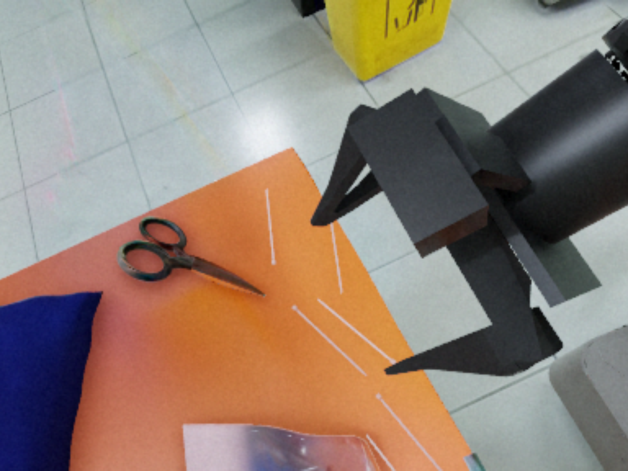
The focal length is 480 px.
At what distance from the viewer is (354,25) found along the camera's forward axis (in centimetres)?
140.2

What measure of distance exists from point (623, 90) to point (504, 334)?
0.095 m

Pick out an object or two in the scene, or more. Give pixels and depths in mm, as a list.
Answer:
- scissors (228, 277): 508 mm

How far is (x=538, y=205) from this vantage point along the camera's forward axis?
0.633ft

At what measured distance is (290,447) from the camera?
0.402 metres

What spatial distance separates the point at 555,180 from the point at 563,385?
1.039 m

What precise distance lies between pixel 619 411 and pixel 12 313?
3.283 feet

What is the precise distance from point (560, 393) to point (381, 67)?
106.7 cm

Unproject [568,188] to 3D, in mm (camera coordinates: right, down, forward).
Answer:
(93, -17, 187)

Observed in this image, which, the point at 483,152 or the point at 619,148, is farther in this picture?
the point at 619,148

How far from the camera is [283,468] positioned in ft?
1.290

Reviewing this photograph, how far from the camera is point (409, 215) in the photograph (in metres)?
0.139

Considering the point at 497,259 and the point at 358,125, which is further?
the point at 497,259

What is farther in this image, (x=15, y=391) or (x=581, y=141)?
(x=15, y=391)

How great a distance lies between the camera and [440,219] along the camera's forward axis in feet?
0.445

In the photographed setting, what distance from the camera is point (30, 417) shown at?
0.426 meters

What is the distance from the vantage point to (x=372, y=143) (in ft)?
0.481

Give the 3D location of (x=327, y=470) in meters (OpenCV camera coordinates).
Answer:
(0.011, 0.189, 0.390)
